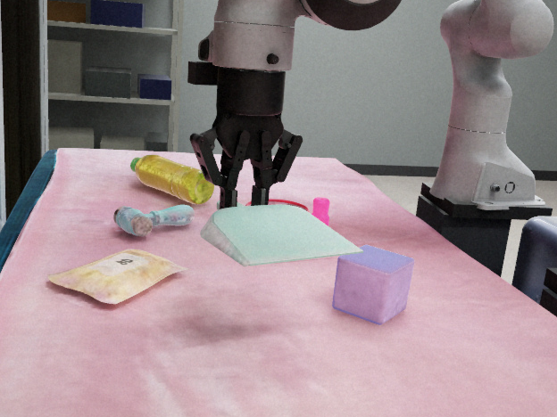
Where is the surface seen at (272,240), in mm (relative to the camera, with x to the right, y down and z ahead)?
(-6, 32, 680)

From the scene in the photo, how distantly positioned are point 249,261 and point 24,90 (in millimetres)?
1534

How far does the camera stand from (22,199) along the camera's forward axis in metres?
1.148

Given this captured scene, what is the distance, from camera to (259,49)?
2.272 ft

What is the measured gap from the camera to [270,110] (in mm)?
723

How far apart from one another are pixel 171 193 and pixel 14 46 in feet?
2.945

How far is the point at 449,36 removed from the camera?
1.300 m

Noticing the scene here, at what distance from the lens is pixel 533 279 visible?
117.1cm

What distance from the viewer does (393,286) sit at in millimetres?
766

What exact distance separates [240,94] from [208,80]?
0.264ft

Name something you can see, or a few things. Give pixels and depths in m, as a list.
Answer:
- yellow food bag (132, 265): 0.829 m
- green dustpan (237, 241): 0.668 m
- turquoise toy hammer (170, 216): 1.040 m
- bottle (155, 169): 1.233 m

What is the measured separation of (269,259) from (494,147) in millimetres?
776

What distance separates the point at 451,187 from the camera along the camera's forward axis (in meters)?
1.298

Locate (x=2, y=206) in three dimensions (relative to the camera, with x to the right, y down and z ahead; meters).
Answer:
(-0.736, -0.006, 1.779)

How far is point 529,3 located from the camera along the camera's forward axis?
1146mm

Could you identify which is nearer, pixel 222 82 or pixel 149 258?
pixel 222 82

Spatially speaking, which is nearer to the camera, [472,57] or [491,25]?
[491,25]

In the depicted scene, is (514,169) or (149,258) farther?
(514,169)
